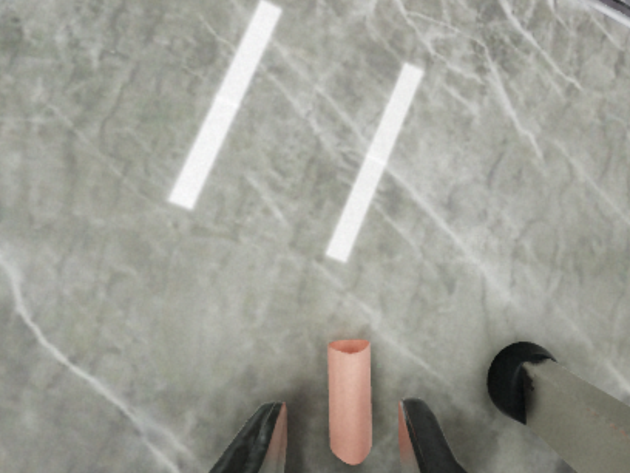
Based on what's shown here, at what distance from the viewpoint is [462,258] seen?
12.0 cm

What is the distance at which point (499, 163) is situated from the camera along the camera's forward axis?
118mm

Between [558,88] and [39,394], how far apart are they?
0.186 metres

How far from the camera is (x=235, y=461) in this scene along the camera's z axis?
7.5 cm

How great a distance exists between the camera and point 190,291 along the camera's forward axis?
116mm

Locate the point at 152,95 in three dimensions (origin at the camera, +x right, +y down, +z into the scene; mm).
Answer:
(-47, -43, 111)

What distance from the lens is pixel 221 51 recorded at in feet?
0.365

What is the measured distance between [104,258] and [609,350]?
166 mm

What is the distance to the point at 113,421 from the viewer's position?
117mm

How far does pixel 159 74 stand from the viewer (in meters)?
0.111

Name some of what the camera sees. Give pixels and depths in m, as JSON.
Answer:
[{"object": "pink pen cap", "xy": [357, 404], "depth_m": 0.108}]

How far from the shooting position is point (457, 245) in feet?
0.392

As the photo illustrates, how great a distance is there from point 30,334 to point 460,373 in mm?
126

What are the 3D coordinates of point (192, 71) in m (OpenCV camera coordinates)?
(-0.036, -0.051, 0.111)

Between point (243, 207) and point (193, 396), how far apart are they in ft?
0.184
